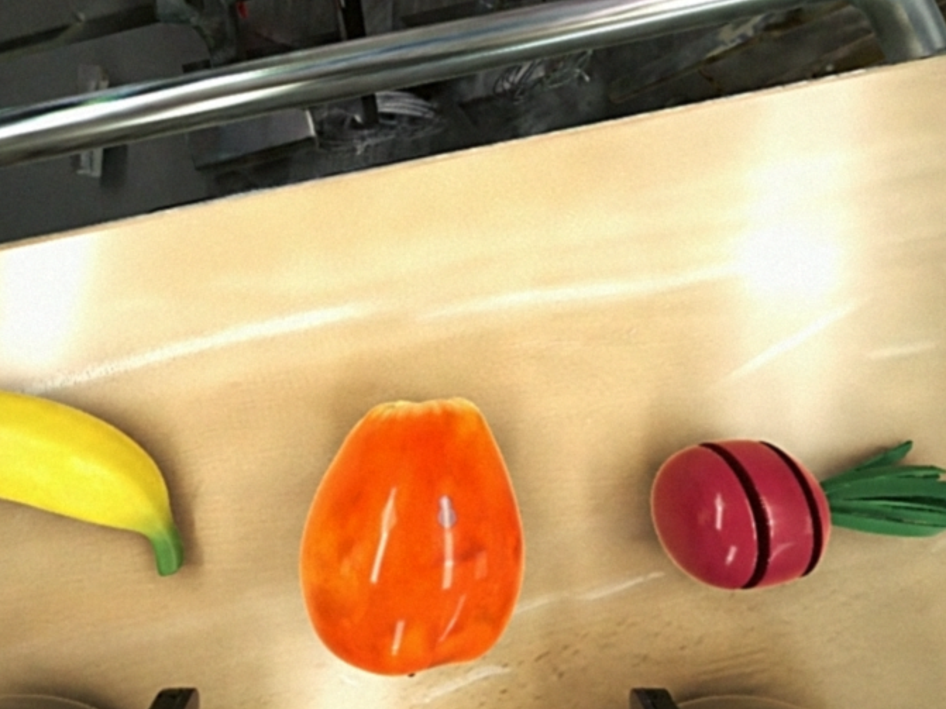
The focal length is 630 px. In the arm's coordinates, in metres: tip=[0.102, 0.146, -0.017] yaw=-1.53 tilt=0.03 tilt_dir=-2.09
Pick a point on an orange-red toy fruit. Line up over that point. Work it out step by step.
Orange-red toy fruit: pixel (379, 578)
Where the gripper would land: (410, 597)
Gap right in the picture ~ -0.009 m
Gap up in the picture ~ 0.005 m
Picture right, in the arm's axes = (cos(yaw), sin(yaw)) = (cos(-1.53), sin(-1.53)) = (0.041, -0.999)
Picture up, in the arm's axes = (-sin(yaw), cos(yaw)) = (0.999, 0.041)
Move = gap right * picture right + gap up * picture up = -0.009 * (0.041, -0.999) + 0.005 * (0.999, 0.041) = (0.005, 0.009) m
Target = tip + move = (0.102, 0.146) + (0.005, 0.009) = (0.107, 0.155) m
Distance to move = sqrt(0.005**2 + 0.009**2) = 0.010 m
Lined up to begin with (within 0.02 m)? 0.010 < 0.02, so yes
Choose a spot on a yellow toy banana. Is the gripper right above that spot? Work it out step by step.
Yellow toy banana: pixel (86, 457)
Where the gripper would land: (410, 597)
Gap right in the picture ~ -0.114 m
Gap up in the picture ~ 0.030 m
Picture right, in the arm's axes = (cos(yaw), sin(yaw)) = (cos(-1.53), sin(-1.53)) = (0.041, -0.999)
Picture up, in the arm's axes = (-sin(yaw), cos(yaw)) = (0.999, 0.041)
Move = gap right * picture right + gap up * picture up = -0.114 * (0.041, -0.999) + 0.030 * (0.999, 0.041) = (0.025, 0.115) m
Target = tip + move = (0.102, 0.146) + (0.025, 0.115) = (0.127, 0.261) m
Distance to move = sqrt(0.025**2 + 0.115**2) = 0.118 m
Lined up (within 0.02 m)? 0.118 >= 0.02, so no
